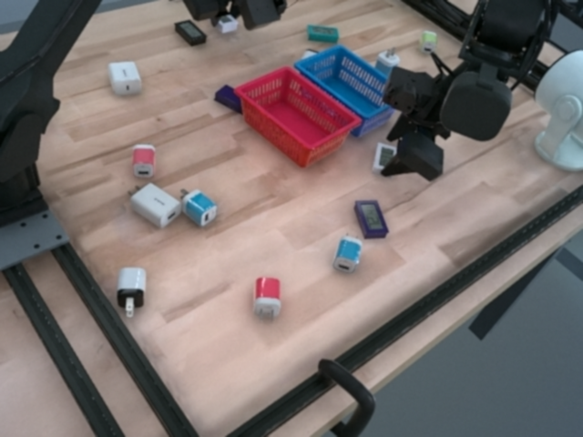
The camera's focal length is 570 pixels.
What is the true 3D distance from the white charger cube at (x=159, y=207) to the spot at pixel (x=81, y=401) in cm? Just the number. 25.1
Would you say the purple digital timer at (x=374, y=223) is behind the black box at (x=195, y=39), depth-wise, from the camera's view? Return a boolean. false
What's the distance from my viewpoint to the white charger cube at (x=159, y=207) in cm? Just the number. 69.4
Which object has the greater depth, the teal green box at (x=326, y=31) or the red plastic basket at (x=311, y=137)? teal green box
